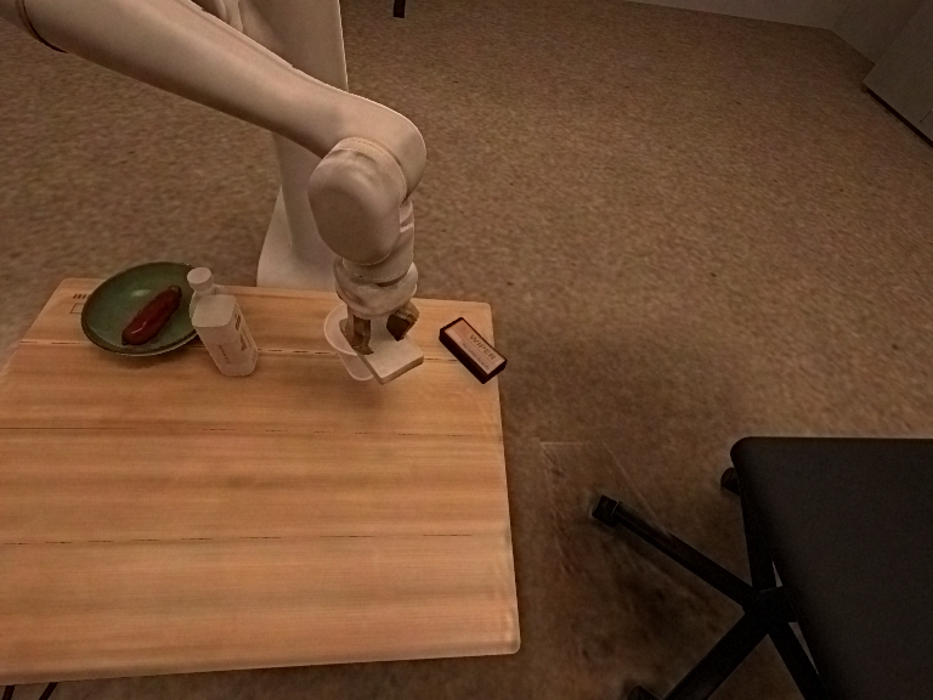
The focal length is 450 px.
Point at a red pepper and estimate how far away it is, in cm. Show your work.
Pixel: (136, 329)
Opposite edges: (129, 343), (180, 286)
Apparent size = sqrt((180 - 129)^2 + (343 - 286)^2) = 76 px
Physical size: about 13.4 cm
Depth = focal length * physical size / apparent size = 450 * 13.4 / 76 = 79.3 cm
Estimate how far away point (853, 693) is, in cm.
58.4
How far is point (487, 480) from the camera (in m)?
0.716
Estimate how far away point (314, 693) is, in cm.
88.8
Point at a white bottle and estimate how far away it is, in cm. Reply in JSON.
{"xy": [216, 327], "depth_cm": 65.4}
